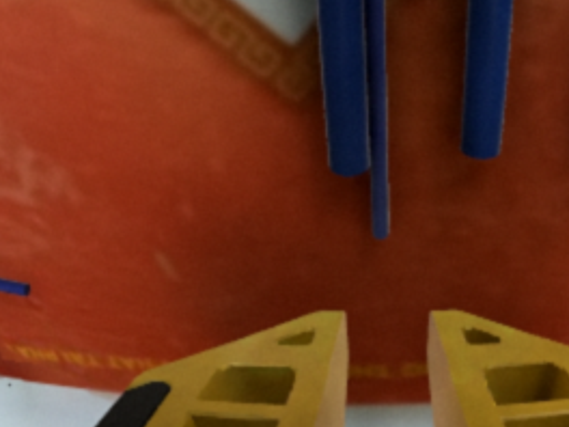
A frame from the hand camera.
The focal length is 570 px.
Operator: Report the depth value at point (207, 175). Give it in inches. Roughly is fine.
Robot: 4
Operator: Tell me the distance from the viewpoint to point (205, 128). Give it in inches. Roughly is fine.
Robot: 4
Operator: Let me check the distance from point (207, 175) to point (526, 128). Give it in inches. Roughly is fine.
Robot: 2
